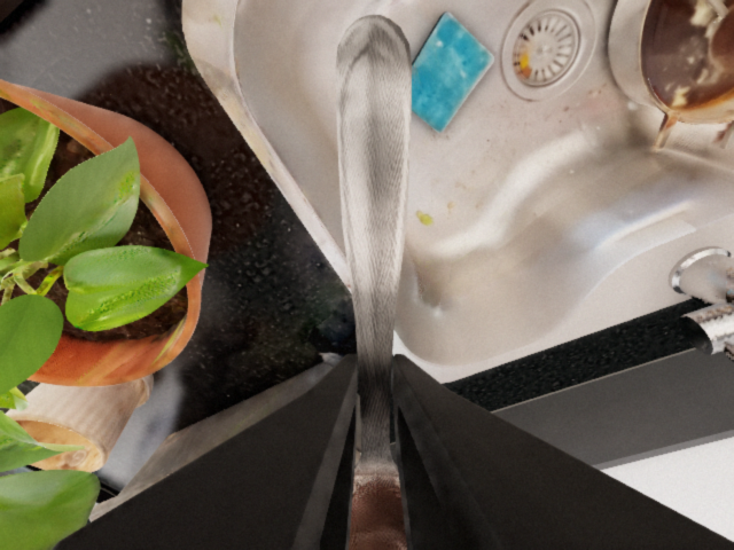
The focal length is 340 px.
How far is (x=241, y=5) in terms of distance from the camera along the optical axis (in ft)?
0.748

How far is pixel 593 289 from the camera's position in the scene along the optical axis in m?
0.347

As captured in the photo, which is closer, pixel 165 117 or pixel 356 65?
pixel 356 65

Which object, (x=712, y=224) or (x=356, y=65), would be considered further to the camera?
(x=712, y=224)

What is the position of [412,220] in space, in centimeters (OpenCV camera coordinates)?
(7.2, -8.7, 53.8)

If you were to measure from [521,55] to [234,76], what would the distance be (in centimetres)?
38.1

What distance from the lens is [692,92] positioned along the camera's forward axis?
0.413m

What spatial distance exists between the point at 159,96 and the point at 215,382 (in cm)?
31.6

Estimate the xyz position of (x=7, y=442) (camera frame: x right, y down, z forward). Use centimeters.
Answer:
(-18.4, 8.6, 17.3)

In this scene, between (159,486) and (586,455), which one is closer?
(159,486)

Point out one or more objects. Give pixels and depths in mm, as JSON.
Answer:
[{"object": "blue sponge", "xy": [440, 68], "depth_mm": 408}, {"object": "silver metal spoon", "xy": [383, 174], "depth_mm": 82}]

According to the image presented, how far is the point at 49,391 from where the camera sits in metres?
0.325

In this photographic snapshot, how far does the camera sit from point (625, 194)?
38.7cm

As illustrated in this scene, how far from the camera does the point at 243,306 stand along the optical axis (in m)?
0.357

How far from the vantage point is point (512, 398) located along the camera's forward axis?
43.9 cm

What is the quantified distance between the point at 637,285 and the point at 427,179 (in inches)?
11.37

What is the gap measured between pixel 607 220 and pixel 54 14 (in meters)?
0.508

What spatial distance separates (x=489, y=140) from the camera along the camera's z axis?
18.70 inches
